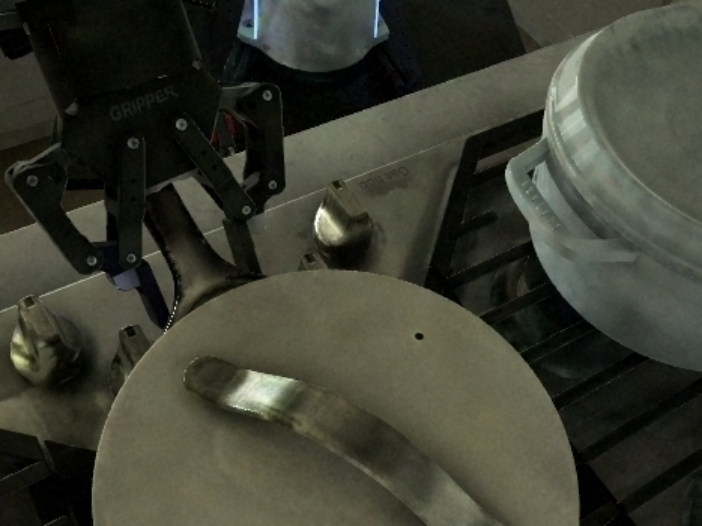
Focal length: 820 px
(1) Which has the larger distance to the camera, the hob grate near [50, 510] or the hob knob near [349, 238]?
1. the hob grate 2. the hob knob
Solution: 2.
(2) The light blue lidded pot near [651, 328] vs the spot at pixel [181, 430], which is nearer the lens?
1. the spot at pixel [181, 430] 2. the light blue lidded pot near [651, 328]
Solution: 1.
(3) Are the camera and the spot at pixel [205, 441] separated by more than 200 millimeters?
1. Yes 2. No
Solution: 1.
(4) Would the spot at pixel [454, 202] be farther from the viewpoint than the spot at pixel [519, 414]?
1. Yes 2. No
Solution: 1.
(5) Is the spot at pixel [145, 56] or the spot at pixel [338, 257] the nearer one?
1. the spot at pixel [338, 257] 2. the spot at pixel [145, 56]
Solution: 2.
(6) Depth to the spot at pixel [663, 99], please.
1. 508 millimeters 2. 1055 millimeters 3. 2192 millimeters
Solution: 1.
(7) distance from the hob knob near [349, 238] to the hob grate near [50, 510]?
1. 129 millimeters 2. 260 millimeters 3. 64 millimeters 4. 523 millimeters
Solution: 2.
